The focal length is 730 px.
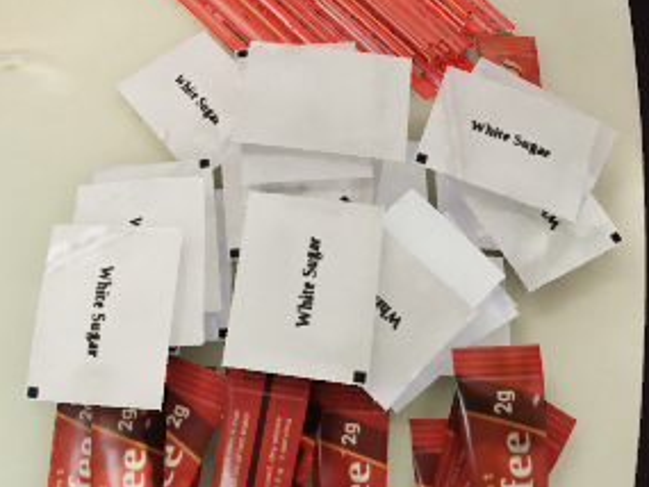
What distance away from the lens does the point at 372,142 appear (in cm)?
23.9

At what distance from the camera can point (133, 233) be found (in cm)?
22.4

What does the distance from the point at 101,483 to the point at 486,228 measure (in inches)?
5.86

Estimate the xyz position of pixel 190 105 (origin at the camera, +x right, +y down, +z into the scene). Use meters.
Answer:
(-0.051, -0.054, 0.276)

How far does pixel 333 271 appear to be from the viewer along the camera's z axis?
8.61 inches

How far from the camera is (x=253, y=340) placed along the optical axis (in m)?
0.21

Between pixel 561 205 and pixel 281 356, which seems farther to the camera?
pixel 561 205

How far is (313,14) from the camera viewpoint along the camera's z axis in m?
0.29

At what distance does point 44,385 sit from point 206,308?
0.191 feet

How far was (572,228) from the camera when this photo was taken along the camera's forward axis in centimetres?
24.1

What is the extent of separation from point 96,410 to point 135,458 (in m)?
0.02

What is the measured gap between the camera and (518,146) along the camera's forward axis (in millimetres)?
238

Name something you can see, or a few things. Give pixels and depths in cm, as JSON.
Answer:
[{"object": "sugar sachet", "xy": [99, 342], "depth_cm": 20.9}, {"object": "red stirrer", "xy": [322, 23], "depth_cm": 28.9}]

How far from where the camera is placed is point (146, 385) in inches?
8.11

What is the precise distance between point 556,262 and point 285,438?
4.21 inches

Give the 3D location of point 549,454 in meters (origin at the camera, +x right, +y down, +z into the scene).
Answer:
(0.071, 0.063, 0.213)

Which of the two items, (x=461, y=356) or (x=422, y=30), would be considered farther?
(x=422, y=30)

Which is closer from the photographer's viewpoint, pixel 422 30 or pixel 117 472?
pixel 117 472
